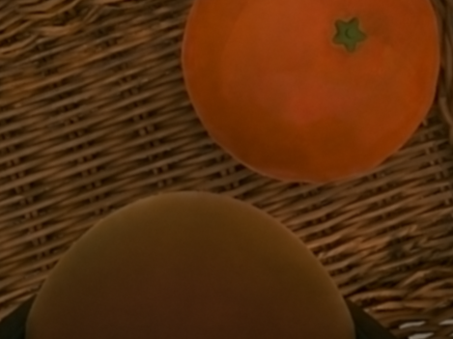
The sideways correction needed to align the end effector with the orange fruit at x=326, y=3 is 32 mm to the right.
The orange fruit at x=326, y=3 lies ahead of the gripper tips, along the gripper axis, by 20 mm.
